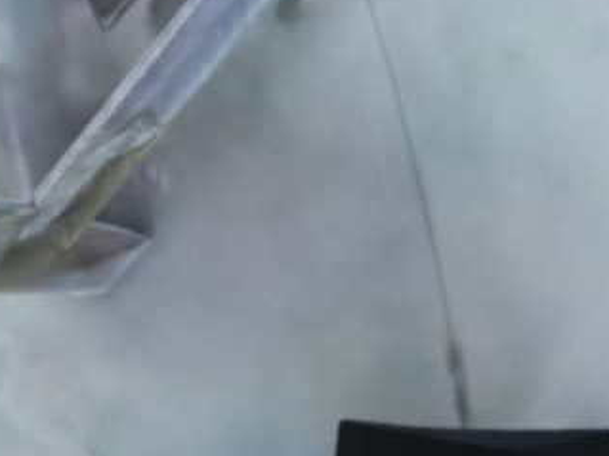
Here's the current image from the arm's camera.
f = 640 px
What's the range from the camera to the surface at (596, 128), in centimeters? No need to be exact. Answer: 39 centimeters
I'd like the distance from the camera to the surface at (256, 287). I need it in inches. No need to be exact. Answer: 17 inches
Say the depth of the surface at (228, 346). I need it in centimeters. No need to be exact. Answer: 44 centimeters
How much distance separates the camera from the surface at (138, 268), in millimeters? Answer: 446 millimeters
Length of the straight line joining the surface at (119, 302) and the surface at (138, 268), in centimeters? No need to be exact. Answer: 3 centimeters
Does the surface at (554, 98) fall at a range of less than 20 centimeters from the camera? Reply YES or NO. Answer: NO
